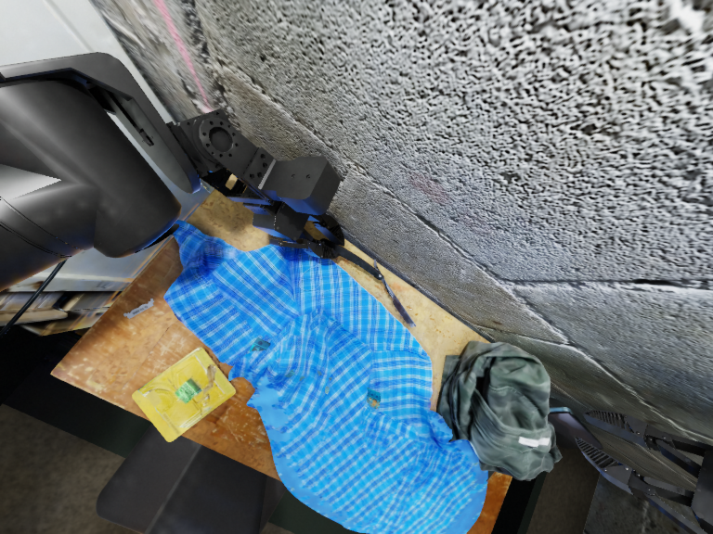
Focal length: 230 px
Which one's nearer, the yellow rectangular panel at (175,388) or pixel (226,176)?
=> pixel (226,176)
Identify the one closer to the camera: pixel (449,85) or the blue checked shirt at (319,308).
=> pixel (449,85)
Does the camera see the black handled folding razor at (355,258) from a shorter distance than pixel (411,51)? True or false?
=> false
Quick one: pixel (32,128) or pixel (209,310), which is farther out from the camera?
=> pixel (209,310)
Please identify which of the crumpled dark green fabric at (501,431) and pixel (679,308) is nearest the camera.
=> pixel (679,308)
